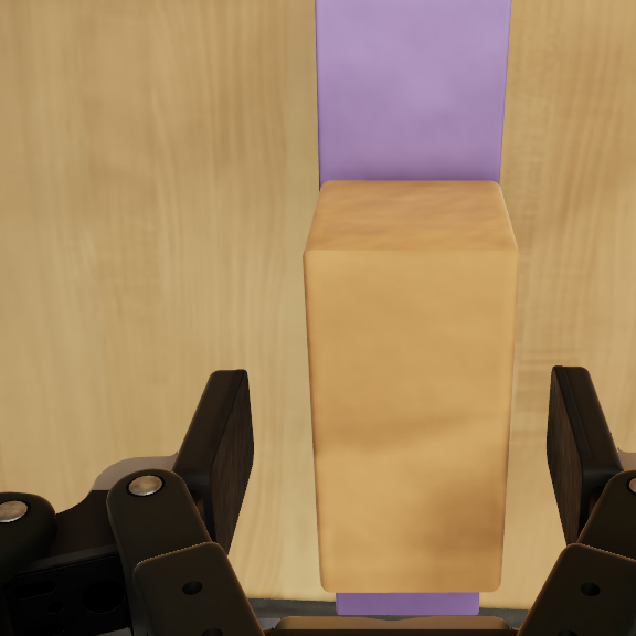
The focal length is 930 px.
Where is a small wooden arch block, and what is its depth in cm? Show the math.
Position in the image: (431, 485)
Edges: (411, 181), (411, 592)
Span in the image = 592 - 181 = 411 px
True span: about 8.2 cm
Distance = focal length * true span / span in the image = 930 * 8.2 / 411 = 18.6 cm
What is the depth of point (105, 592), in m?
0.14
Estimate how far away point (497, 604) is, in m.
0.48
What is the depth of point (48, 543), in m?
0.14
